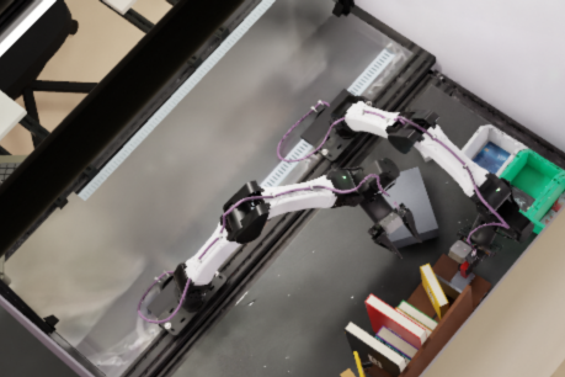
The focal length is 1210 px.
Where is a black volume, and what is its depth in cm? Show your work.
Pixel: (372, 344)
Endpoints: (346, 334), (401, 372)
Size in pixels = √((401 - 346)² + (372 - 334)²) = 67 px
True size ≈ 15.9 cm
Distance = focal length · true size / size in pixels = 1210 · 15.9 / 67 = 287.1 cm
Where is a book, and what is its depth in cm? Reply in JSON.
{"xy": [427, 281], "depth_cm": 287.8}
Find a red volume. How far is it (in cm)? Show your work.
Pixel: (403, 328)
Endpoints: (367, 308), (422, 345)
Size in pixels = √((422 - 367)² + (345 - 308)²) = 66 px
True size ≈ 15.6 cm
Distance = focal length · true size / size in pixels = 1210 · 15.6 / 66 = 286.0 cm
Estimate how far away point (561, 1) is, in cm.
259.0
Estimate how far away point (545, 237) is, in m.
2.074
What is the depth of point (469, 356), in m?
2.155
